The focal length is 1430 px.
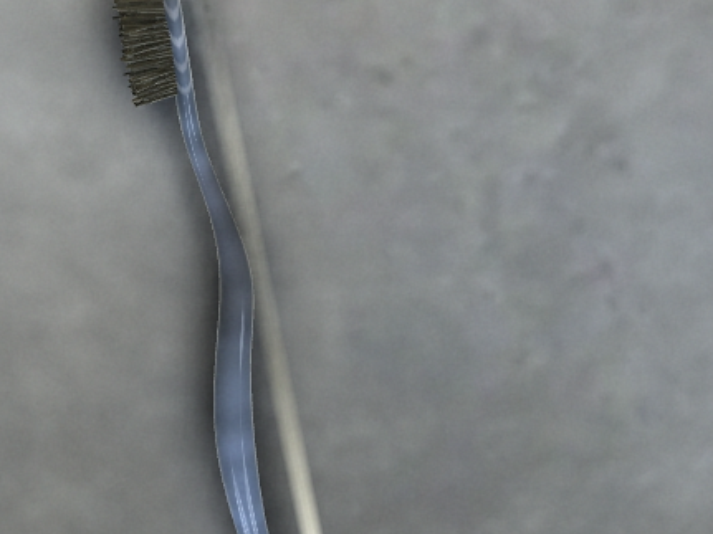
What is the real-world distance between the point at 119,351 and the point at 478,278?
0.10 metres

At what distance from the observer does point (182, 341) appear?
1.313 ft

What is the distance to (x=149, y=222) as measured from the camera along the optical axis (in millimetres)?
387

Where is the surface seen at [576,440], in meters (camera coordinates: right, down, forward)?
(0.064, 0.050, 0.421)

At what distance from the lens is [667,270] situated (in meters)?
0.40

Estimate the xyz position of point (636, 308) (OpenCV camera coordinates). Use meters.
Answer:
(0.078, 0.012, 0.407)

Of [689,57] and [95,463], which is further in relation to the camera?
[95,463]

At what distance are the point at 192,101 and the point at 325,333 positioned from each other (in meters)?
0.08

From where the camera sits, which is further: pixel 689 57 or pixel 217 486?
pixel 217 486

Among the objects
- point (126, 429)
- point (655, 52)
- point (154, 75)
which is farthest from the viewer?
point (126, 429)

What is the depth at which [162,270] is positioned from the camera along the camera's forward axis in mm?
392

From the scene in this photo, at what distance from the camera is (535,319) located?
40.6cm

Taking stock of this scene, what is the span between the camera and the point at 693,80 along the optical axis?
38.5 cm

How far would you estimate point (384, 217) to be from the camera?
0.39 m

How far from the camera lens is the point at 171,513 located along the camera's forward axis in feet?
1.38

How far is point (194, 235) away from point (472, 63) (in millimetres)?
88

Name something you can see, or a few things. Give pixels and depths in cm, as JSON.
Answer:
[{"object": "blue toothbrush", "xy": [159, 27], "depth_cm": 35.7}]

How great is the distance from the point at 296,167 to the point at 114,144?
49mm
